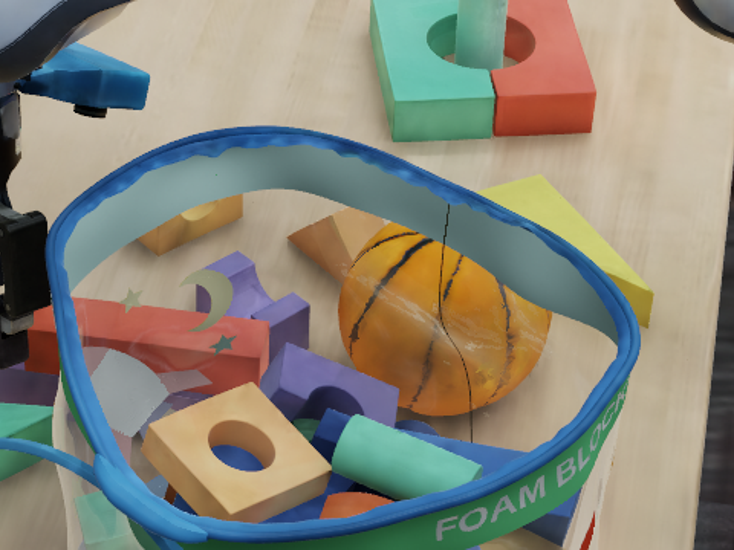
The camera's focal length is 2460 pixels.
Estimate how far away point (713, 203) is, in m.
1.785
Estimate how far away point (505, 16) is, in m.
1.852
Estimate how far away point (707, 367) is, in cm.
164.5
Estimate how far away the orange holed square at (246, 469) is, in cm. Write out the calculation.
Physical span ≈ 7.9 cm
Edge pixels: (188, 407), (284, 511)
Span in pixels = sqrt((284 - 188)^2 + (511 - 407)^2) = 142 px
Distance = focal length * physical span / span in pixels = 2460 * 7.9 / 142 = 136.9 cm
